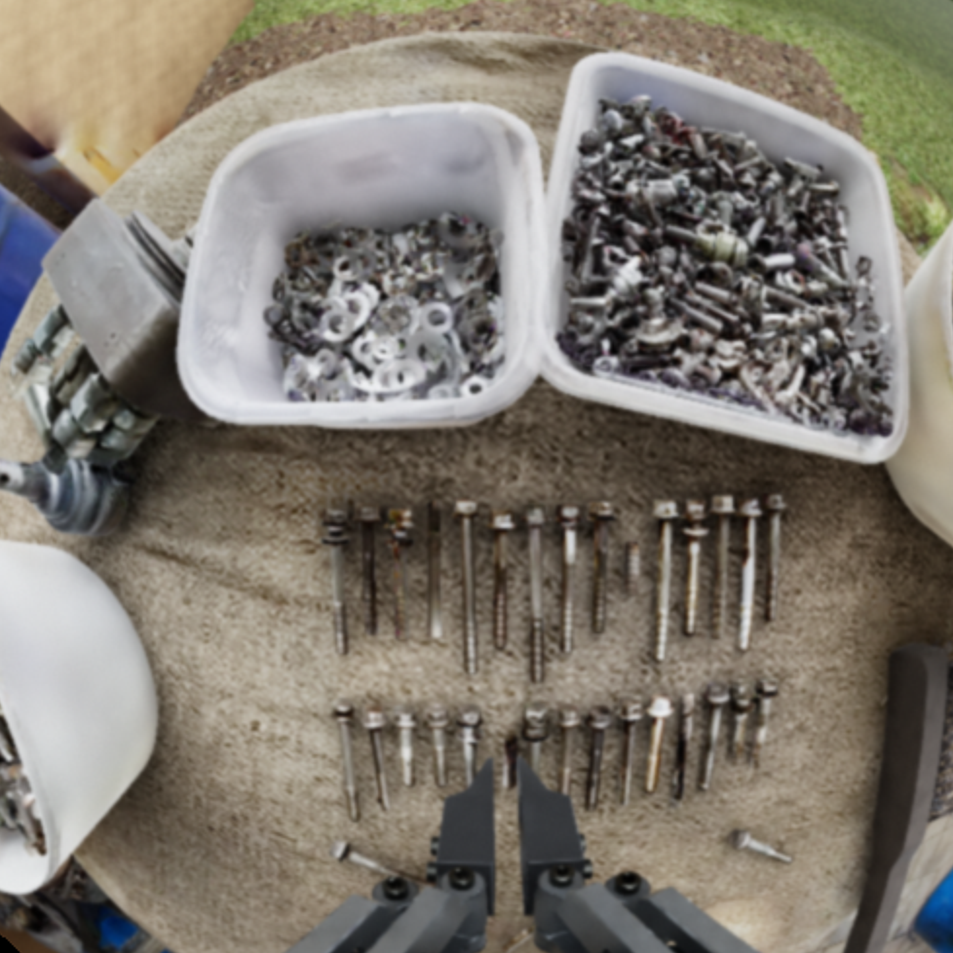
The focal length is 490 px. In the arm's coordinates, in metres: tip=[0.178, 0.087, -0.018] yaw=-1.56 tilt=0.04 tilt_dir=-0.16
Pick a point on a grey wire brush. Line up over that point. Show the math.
Grey wire brush: at (905, 731)
Going straight down, the gripper lands at: (503, 726)
Offset right in the image ≈ 0.182 m
Offset up in the image ≈ -0.029 m
Image right, in the arm's axes = (cos(yaw), sin(yaw)) = (cos(-1.56), sin(-1.56)) = (0.011, -1.000)
Image up, in the arm's axes = (-sin(yaw), cos(yaw)) = (1.000, 0.011)
Move = offset right × image right + offset up × image up = 0.182 × (0.011, -1.000) + (-0.029) × (1.000, 0.011) = (-0.027, -0.182) m
Goal = tip + move = (0.178, 0.087) + (-0.027, -0.182) = (0.151, -0.095) m
Distance to move = √((-0.027)² + (-0.182)²) = 0.184 m
Lined up before the move (within 0.02 m)? 0.184 ≥ 0.02, so no
